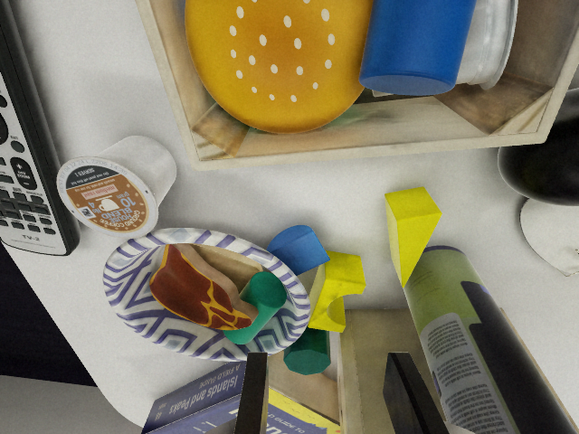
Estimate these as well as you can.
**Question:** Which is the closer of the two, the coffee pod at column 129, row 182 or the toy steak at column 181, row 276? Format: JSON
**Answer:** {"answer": "coffee pod"}

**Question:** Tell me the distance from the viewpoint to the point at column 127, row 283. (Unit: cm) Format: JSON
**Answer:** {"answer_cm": 21.2}

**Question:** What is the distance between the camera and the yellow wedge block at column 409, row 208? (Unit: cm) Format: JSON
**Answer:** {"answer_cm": 17.1}

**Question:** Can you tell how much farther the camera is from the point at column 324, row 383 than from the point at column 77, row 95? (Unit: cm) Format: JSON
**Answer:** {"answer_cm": 16.4}

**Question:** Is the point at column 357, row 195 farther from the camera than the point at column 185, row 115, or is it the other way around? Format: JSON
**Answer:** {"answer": "point at column 357, row 195"}

